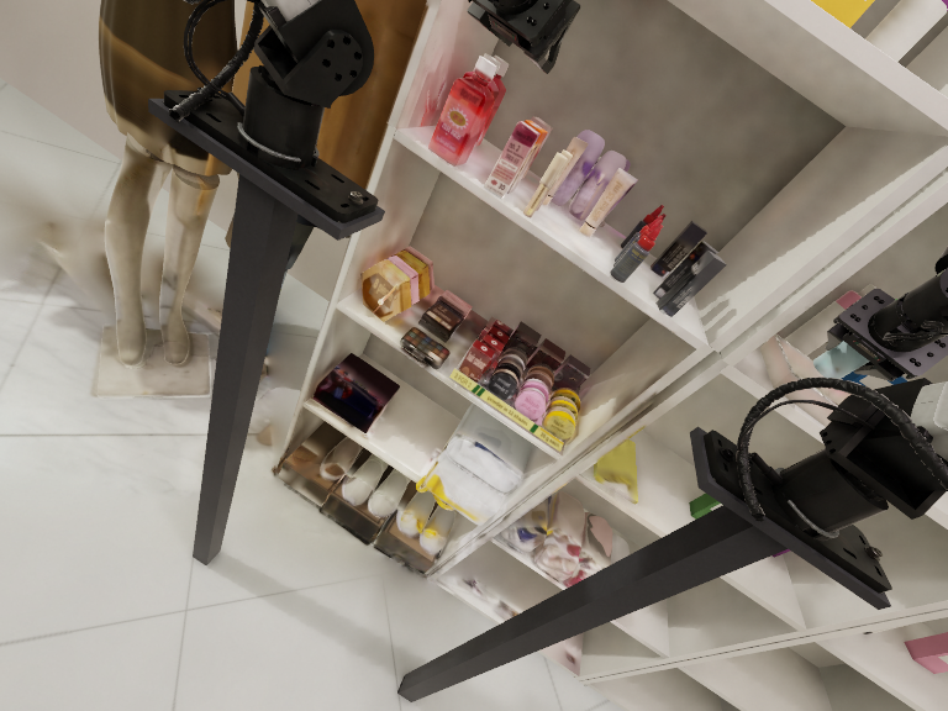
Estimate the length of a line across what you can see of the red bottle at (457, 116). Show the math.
Actual size ≈ 6.8 cm
Edge pixels: (443, 109), (482, 128)
Apparent size = √((482 − 443)² + (128 − 109)²) = 43 px
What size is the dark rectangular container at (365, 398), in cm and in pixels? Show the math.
Actual size ≈ 17.6 cm
Edge pixels: (328, 373), (384, 411)
Apparent size = √((384 − 328)² + (411 − 373)²) = 68 px
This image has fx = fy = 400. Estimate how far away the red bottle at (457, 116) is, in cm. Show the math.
Distance from the camera = focal length × actual size ÷ apparent size = 400 × 6.8 ÷ 43 = 63.3 cm
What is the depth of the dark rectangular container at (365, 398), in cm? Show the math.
Distance from the camera = focal length × actual size ÷ apparent size = 400 × 17.6 ÷ 68 = 103.5 cm
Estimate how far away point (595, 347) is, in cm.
103.5
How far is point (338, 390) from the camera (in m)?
1.048
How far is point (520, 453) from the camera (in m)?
1.041
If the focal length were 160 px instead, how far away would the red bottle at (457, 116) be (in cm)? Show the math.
Distance from the camera = focal length × actual size ÷ apparent size = 160 × 6.8 ÷ 43 = 25.3 cm
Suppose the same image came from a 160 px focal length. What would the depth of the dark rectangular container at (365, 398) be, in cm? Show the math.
Distance from the camera = focal length × actual size ÷ apparent size = 160 × 17.6 ÷ 68 = 41.4 cm
